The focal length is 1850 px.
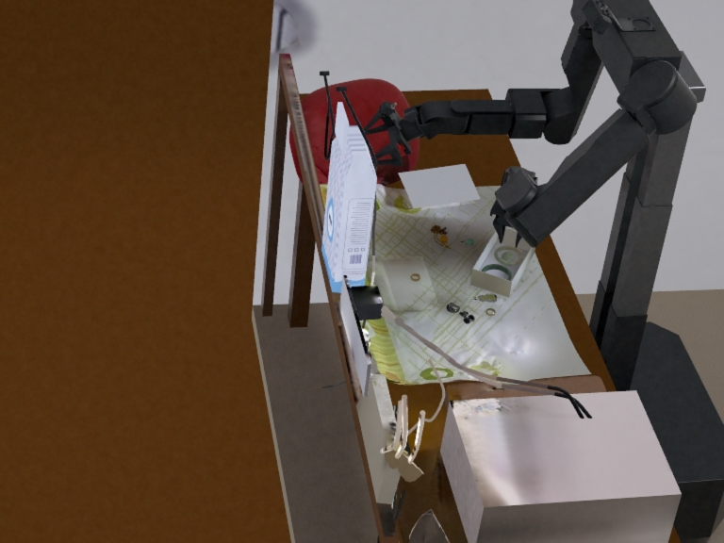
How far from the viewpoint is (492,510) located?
11.629ft

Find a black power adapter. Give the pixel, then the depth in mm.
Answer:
(372, 299), 3720 mm

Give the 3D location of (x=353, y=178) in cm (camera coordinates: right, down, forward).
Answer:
(-1.7, -19.3, 384.7)

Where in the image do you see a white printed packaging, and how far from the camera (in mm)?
[348, 146], 3871 mm

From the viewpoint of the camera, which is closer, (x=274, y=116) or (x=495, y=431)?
(x=495, y=431)

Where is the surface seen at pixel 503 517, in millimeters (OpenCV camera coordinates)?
(273, 472, 3562)

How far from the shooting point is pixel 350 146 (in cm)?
386.3

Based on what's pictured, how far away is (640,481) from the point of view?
3.632 metres

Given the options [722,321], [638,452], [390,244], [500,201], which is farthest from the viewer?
[722,321]

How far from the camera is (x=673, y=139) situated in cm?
417.5

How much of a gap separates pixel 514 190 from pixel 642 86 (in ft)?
1.141

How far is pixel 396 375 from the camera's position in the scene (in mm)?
3991

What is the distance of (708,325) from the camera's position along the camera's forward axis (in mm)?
5438

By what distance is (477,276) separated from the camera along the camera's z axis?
4.263 meters

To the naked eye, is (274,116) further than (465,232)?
Yes

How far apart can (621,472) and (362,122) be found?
1.323 metres

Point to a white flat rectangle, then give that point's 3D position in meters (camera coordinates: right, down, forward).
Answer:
(419, 189), at (0.138, -0.197, 4.480)

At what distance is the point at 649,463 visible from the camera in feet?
12.057

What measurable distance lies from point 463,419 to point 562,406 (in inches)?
8.43

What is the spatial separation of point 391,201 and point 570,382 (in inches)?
29.76
